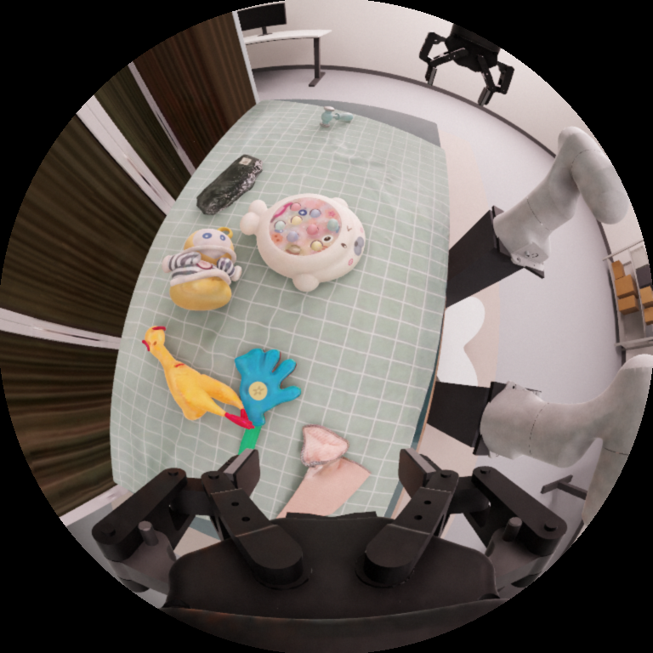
Operator: How far away from the viewer does the blue hand clapper at (266,381) sit?
Robot: Roughly 38.5 cm.
Operator: what depth is the surface at (510,212) at
Robot: Roughly 39.7 cm.
Operator: Please verify whether the lens is less than 57 cm from the plush toy at (210,281). (Y/N)
Robot: Y.
Operator: What distance separates the orange rubber chicken at (195,405) from the camera?
Robot: Roughly 34.0 cm.
Operator: From this vantage point, how far off is the pink cloth at (324,479)?
Robot: Roughly 34.6 cm.
